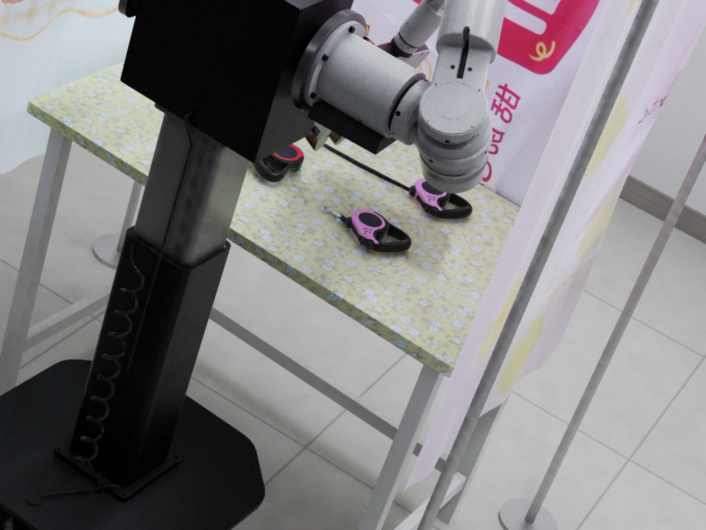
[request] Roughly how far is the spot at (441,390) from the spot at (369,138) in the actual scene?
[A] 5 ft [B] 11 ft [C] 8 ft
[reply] A
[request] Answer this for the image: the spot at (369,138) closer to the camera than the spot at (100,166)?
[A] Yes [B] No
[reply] A
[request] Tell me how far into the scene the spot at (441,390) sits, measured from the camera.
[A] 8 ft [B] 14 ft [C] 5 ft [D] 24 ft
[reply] B
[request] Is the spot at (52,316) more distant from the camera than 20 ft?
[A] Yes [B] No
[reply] B
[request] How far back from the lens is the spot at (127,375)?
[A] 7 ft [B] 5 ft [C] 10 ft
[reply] C
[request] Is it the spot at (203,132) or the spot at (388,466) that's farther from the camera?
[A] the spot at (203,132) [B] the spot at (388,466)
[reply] B
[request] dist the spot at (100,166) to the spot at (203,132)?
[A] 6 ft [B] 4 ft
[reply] A
